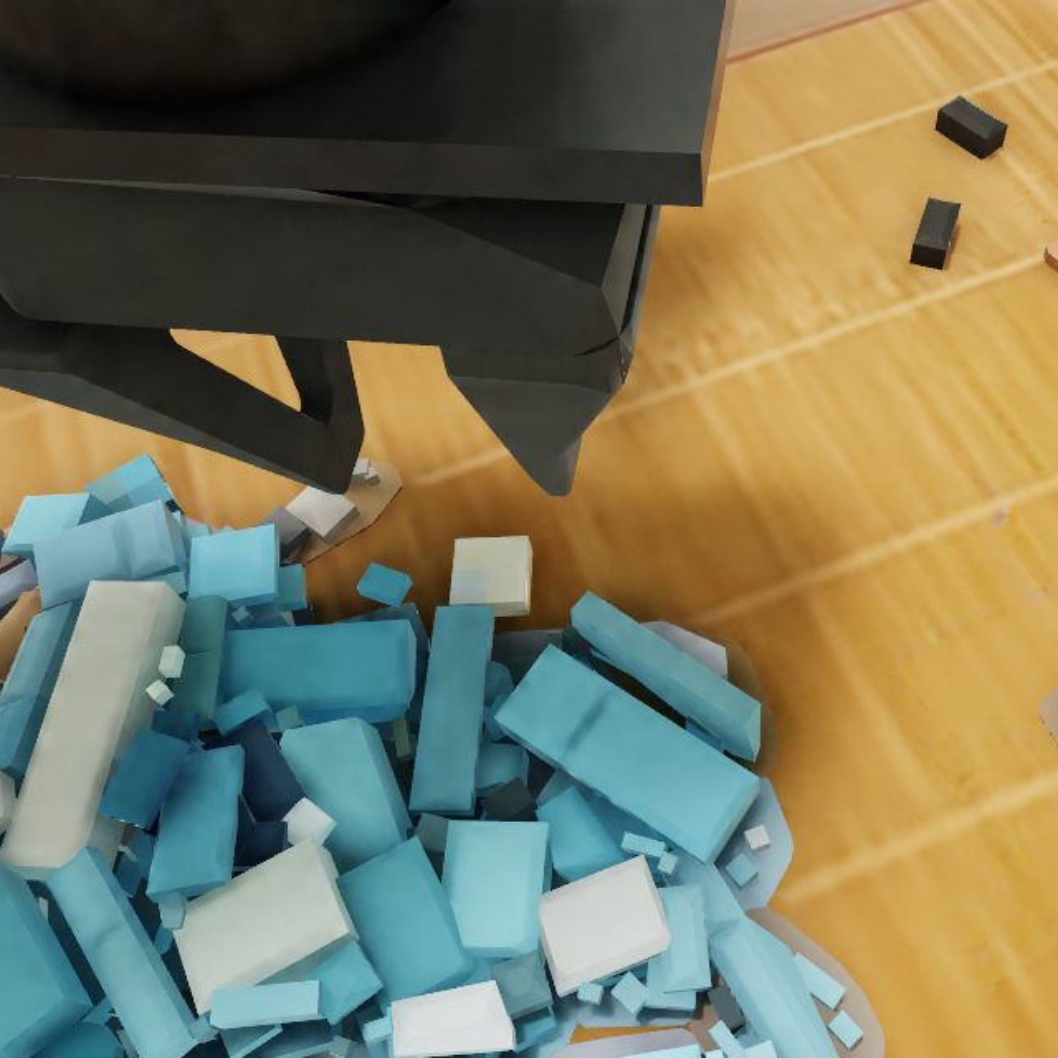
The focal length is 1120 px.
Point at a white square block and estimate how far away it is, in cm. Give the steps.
Pixel: (485, 561)
Endpoints: (451, 576), (532, 576)
Size in the image = 532 − 451 = 81 px
True size ≈ 1.6 cm
Depth = focal length × true size / size in the image = 1120 × 1.6 / 81 = 22.1 cm
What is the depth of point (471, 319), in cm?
11.6
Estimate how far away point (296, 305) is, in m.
0.119
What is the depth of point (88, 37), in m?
0.095
